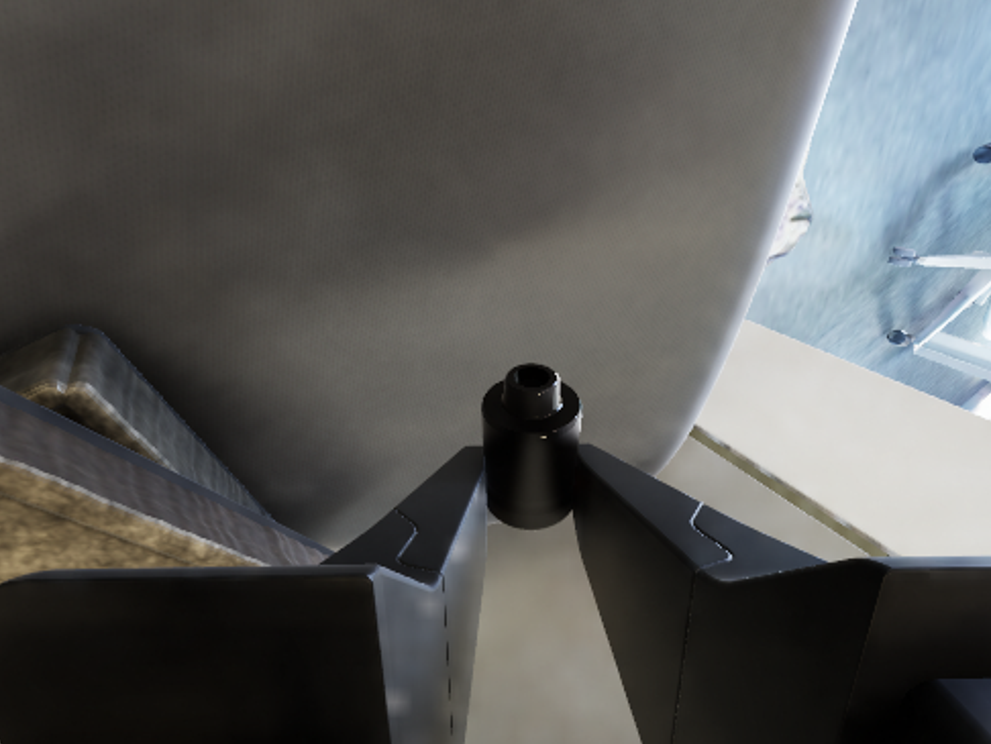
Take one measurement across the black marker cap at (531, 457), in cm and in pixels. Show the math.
True span ≈ 3.2 cm
Opposite edges: (531, 362), (531, 529)
Span in pixels = 529 − 362 = 167 px
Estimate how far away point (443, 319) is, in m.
0.18
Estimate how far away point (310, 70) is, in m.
0.14
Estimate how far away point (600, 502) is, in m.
0.08
